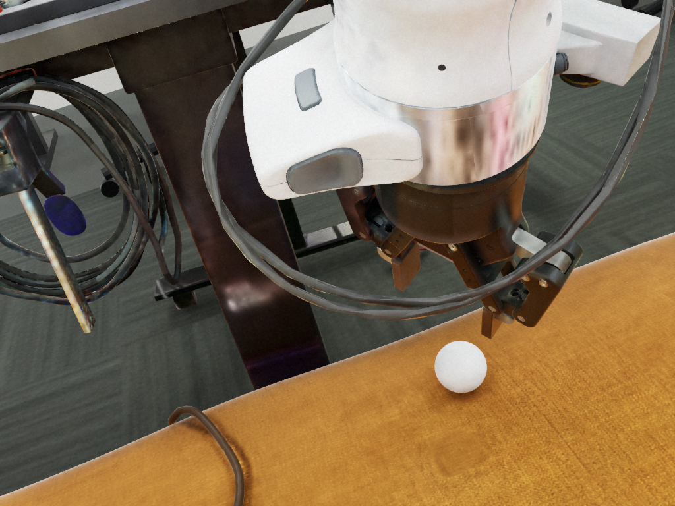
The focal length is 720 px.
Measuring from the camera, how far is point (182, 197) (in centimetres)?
62.2

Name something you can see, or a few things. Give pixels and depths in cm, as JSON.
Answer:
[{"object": "small white ball", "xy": [467, 368], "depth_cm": 50.5}, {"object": "black cable", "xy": [190, 409], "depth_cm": 58.7}]

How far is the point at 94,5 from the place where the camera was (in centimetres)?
51.0

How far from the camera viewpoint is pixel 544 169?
5.781ft

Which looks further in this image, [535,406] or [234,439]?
[234,439]

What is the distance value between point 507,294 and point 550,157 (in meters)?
1.49

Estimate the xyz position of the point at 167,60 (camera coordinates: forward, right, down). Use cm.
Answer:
(56.6, -13.3, -15.1)

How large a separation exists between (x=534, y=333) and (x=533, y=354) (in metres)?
0.03

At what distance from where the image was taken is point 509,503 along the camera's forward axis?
0.44 meters

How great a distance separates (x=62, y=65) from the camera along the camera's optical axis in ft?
1.84

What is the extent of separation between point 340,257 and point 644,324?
112.5cm

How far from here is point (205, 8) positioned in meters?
0.48

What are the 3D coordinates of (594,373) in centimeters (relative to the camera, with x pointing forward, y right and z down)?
(50.8, 18.1, 8.5)

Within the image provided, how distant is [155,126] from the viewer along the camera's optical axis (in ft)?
1.94

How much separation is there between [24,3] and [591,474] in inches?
19.97

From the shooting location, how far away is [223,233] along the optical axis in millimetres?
643

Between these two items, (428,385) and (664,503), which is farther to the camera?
(428,385)
